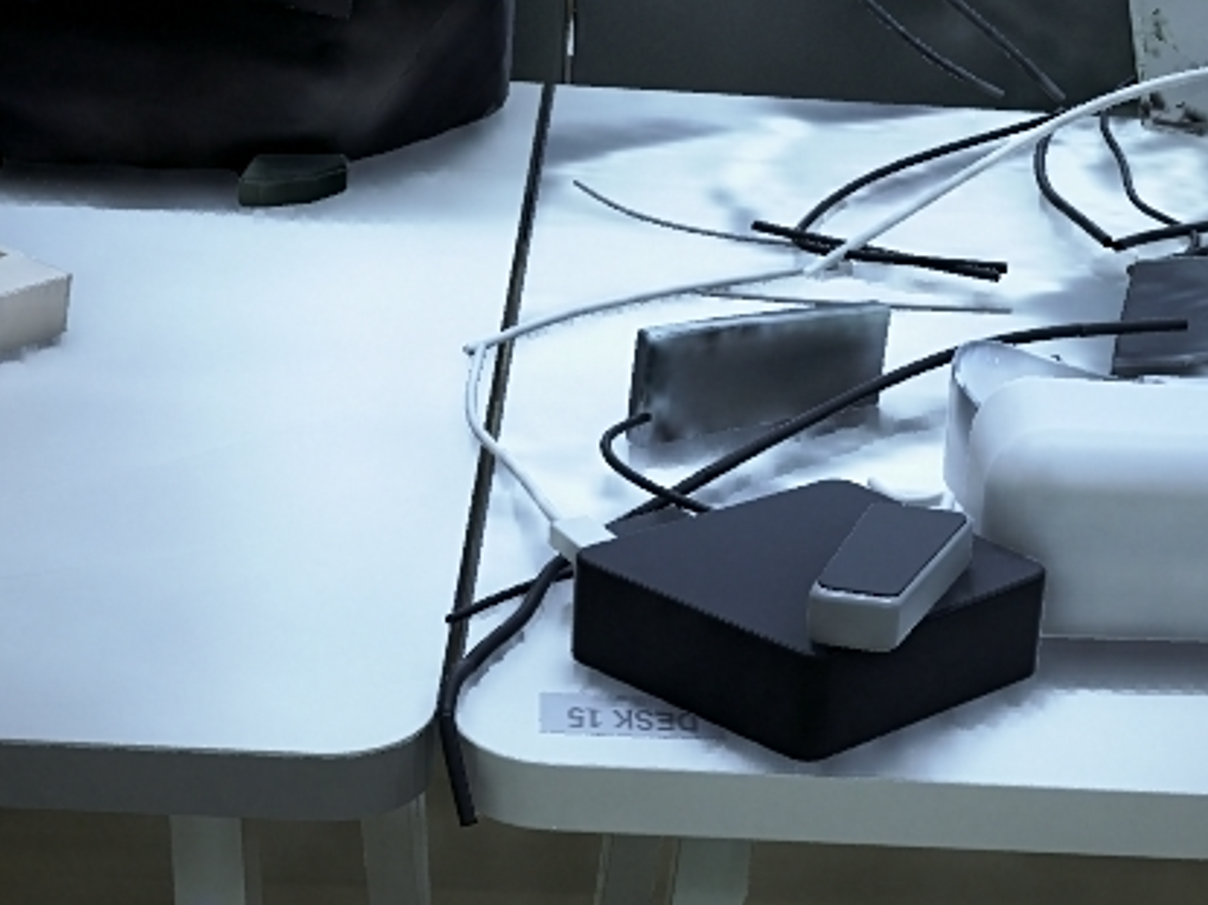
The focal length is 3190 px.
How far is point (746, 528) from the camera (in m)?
1.112
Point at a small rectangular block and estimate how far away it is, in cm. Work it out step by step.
Position in the image: (909, 542)
Opposite edges: (844, 544), (931, 606)
Size in pixels = √((931 - 844)² + (606 - 544)²) = 107 px
Actual size ≈ 3.5 cm
Depth = focal length × actual size / size in pixels = 3190 × 3.5 / 107 = 104.3 cm
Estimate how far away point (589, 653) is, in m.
1.087
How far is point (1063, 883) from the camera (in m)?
2.399
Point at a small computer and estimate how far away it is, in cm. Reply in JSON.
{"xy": [694, 600], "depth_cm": 105.5}
